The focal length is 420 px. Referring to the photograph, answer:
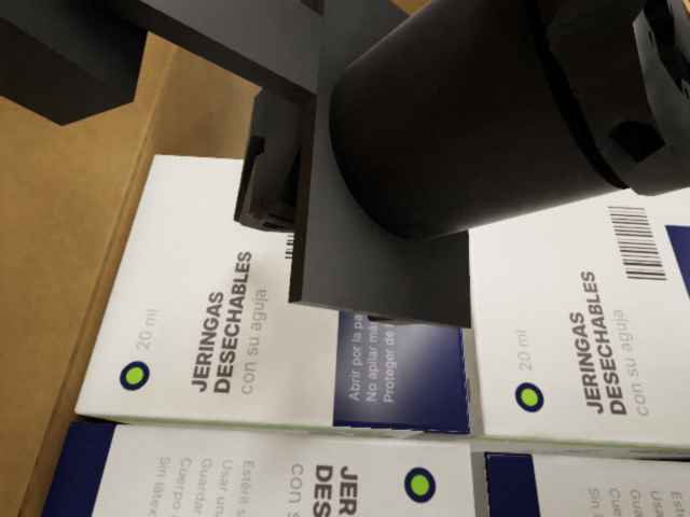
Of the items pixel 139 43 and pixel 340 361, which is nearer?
pixel 139 43

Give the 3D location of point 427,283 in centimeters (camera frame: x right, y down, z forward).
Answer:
(2.4, 0.8, 12.4)

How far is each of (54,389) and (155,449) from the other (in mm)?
50

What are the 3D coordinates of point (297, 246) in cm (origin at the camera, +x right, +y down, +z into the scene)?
(-1.2, -0.3, 10.1)

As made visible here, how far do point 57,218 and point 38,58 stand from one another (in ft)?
0.48

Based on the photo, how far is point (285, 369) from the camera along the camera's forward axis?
7.84 inches

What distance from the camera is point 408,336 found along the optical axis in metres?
0.21

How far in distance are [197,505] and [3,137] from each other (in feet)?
0.56

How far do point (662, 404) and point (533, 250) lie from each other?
0.306 feet

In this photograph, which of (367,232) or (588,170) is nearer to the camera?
(588,170)

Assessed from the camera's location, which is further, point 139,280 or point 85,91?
point 139,280

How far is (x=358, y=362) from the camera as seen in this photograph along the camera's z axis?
0.662 ft

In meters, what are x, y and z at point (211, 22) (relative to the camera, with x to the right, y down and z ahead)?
(-0.024, -0.043, 0.075)

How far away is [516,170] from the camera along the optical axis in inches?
3.24

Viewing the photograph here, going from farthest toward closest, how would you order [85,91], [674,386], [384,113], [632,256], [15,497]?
[632,256] → [674,386] → [15,497] → [384,113] → [85,91]

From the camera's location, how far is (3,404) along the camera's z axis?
6.28 inches

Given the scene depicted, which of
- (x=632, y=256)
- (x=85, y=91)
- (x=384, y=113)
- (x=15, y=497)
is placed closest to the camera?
(x=85, y=91)

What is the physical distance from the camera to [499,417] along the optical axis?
0.19m

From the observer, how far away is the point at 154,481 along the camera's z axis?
177mm

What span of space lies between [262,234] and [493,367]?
13.8cm

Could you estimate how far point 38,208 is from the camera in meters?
0.18

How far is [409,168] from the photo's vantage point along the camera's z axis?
3.74 inches

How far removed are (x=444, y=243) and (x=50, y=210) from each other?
0.562ft
